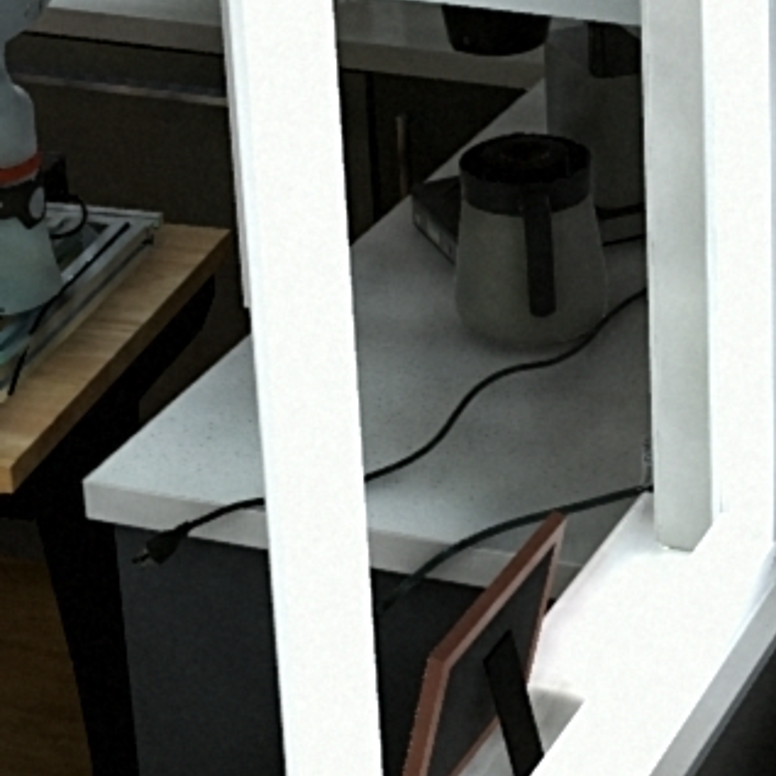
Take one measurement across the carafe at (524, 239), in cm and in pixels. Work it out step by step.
Physical size ≈ 14.0 cm
Opposite edges: (458, 239), (599, 239)
Size in the image = 599 - 458 = 141 px
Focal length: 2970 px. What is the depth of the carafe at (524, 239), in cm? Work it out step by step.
Depth = focal length × physical size / size in the image = 2970 × 14.0 / 141 = 294.9 cm
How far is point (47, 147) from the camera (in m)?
4.016
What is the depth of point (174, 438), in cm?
279.1
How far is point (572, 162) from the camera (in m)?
3.010
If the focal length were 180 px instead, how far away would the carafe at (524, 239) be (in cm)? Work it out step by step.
Depth = focal length × physical size / size in the image = 180 × 14.0 / 141 = 17.9 cm
